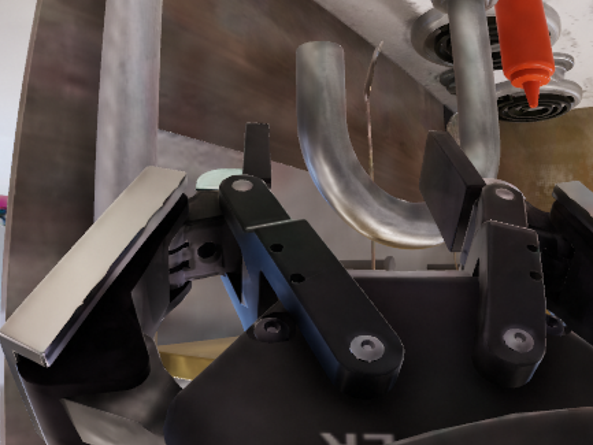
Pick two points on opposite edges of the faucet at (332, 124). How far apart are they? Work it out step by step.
Real span ~ 8.4 cm
Opposite edges: (295, 55), (399, 249)
Apparent span = sqrt((399 - 295)**2 + (249 - 55)**2) = 220 px
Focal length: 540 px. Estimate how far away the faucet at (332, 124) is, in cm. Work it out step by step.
Distance = focal length * real span / apparent span = 540 * 8.4 / 220 = 20.6 cm
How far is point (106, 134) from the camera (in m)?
0.199
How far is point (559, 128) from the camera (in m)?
0.598
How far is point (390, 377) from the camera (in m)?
0.071
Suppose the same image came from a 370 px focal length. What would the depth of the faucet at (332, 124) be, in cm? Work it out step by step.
Distance = focal length * real span / apparent span = 370 * 8.4 / 220 = 14.1 cm
